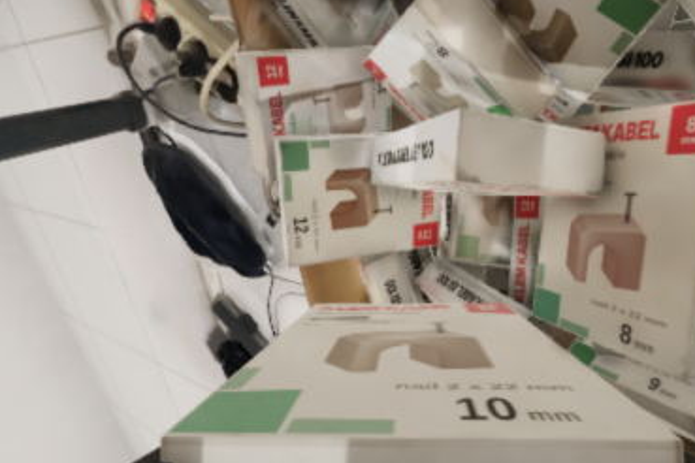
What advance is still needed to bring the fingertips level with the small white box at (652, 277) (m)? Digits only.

0.071

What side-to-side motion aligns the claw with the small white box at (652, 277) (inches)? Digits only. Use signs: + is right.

+3.4

